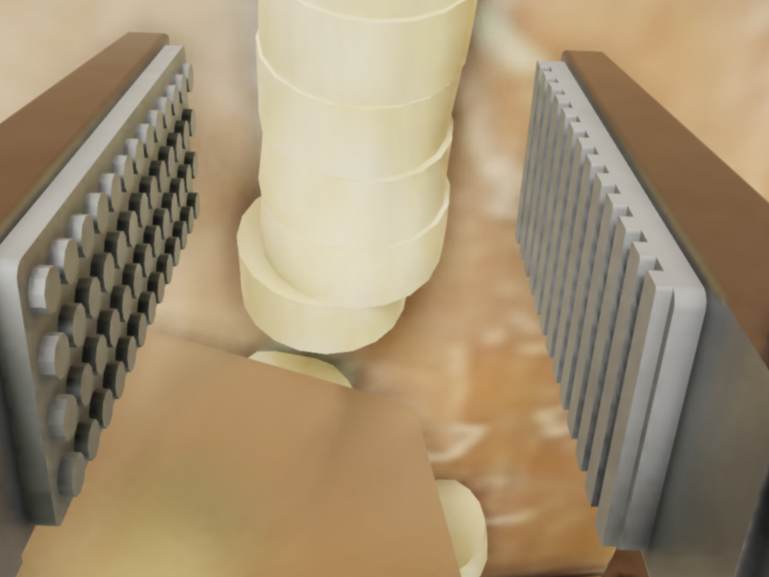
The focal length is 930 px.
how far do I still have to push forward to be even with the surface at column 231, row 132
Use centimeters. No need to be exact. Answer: Something like 2 cm.
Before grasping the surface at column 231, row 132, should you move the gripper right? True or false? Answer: false
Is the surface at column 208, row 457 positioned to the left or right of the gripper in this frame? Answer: It's left for the surface at column 208, row 457.
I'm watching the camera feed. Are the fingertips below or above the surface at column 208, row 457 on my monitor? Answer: In the camera image, the fingertips are above the surface at column 208, row 457.
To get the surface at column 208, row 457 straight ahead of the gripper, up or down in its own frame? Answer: Shift down.
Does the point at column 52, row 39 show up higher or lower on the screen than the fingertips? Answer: The point at column 52, row 39 is higher in the 2D image.
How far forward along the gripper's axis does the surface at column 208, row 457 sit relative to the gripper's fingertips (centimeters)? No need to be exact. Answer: 1 cm from the fingertips.
